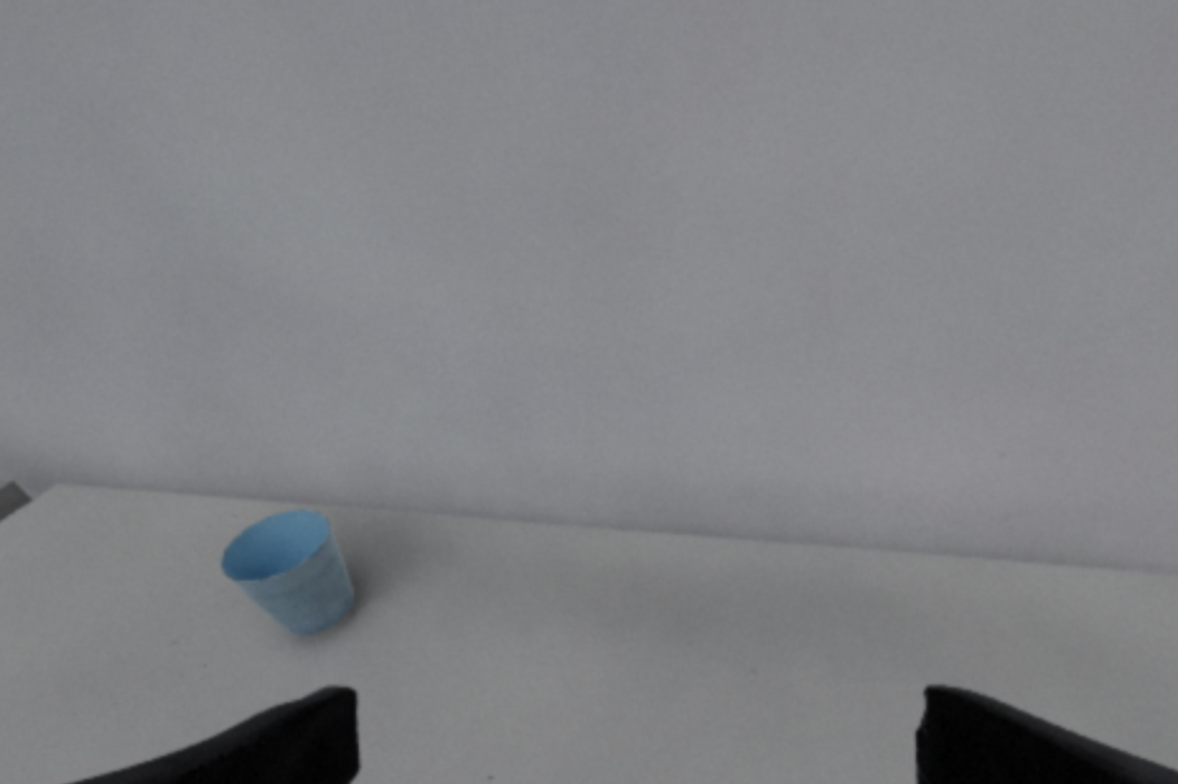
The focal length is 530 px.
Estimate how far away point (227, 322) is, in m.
0.435
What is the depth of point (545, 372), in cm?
41.7
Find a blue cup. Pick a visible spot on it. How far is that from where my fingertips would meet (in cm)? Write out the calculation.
Where the fingertips would meet: at (646, 732), depth ≈ 9.4 cm
Blue cup: at (268, 551), depth ≈ 43.0 cm
Forward = object depth − fingertip depth = 43.0 − 9.4 = 33.6 cm
Right of the fingertips ≈ -29.6 cm
Down from the fingertips ≈ 2.0 cm
Distance = √(forward² + right² + down²) = √(33.6² + (-29.6)² + 2.0²) = 44.8 cm
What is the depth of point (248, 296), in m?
0.417
